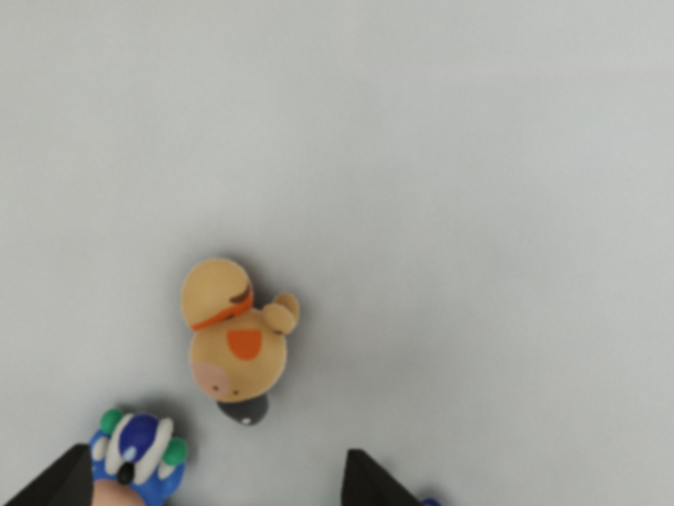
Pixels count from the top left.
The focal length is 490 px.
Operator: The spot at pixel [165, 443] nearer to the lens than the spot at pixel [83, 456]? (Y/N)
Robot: N
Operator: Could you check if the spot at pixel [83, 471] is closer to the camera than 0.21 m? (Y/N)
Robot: Y
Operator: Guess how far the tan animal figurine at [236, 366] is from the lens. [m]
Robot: 0.150 m
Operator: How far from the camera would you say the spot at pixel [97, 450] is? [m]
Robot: 0.161 m
